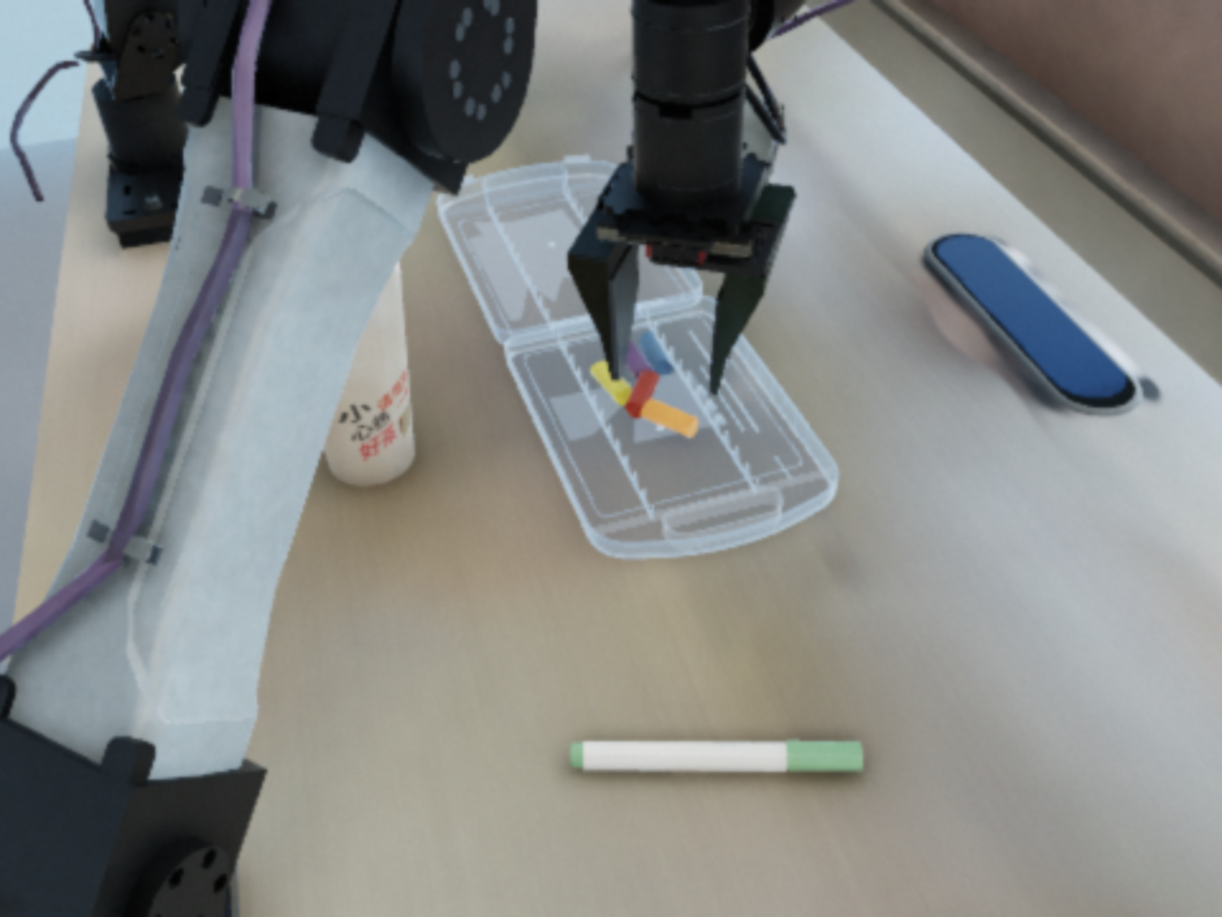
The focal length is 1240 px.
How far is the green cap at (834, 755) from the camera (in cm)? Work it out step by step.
Real span ≈ 3.2 cm
Edges: (786, 755), (862, 755)
Apparent span = 862 - 786 = 76 px
Depth = focal length × real span / apparent span = 1240 × 3.2 / 76 = 52.2 cm
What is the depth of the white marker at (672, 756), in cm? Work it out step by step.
Real span ≈ 9.3 cm
Edges: (570, 756), (786, 756)
Apparent span = 786 - 570 = 216 px
Depth = focal length × real span / apparent span = 1240 × 9.3 / 216 = 53.4 cm
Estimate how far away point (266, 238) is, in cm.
35.7
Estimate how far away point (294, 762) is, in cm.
55.9
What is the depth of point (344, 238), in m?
0.365
